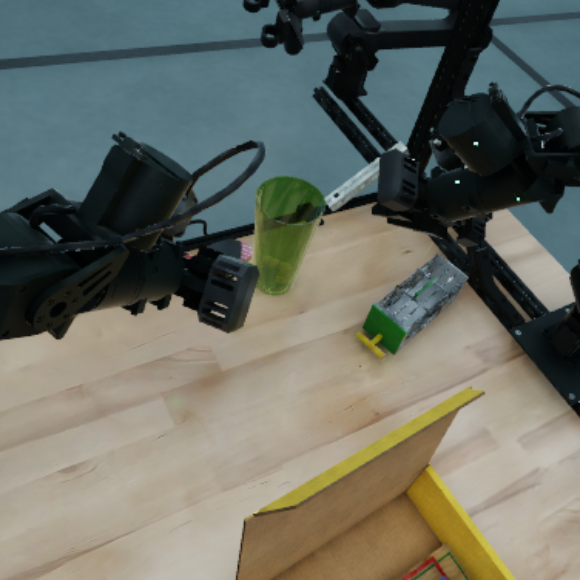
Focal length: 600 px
For my depth test, please say which of the mailer box located at (296, 540) and the green clear cup located at (279, 209) is the farther object. Answer in JSON. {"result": "green clear cup"}
Give me the direct distance from the cage located at (438, 295) to the mailer box located at (296, 540). (Unit: inches) Answer in JSON. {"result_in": 18.0}
How far off is the point at (87, 489) from whoever took this picture, in inches? Answer in JSON. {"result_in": 25.4}
Tell me if the point at (0, 264) is nearer to the camera than 7 inches. Answer in JSON. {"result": false}
Tell me how far into the scene the point at (6, 110) sits, measured from the camera. (Unit: inches) Answer in JSON. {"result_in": 88.0}
How far is the cage located at (438, 295) from me, looking through this camera, in inches? Answer in JSON. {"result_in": 35.0}
Depth reading at the point at (111, 475), in inches? Answer in JSON. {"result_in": 25.9}
Could you check which is nearer to the camera, the point at (244, 458) or the point at (269, 114)? Answer in JSON. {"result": "point at (244, 458)"}
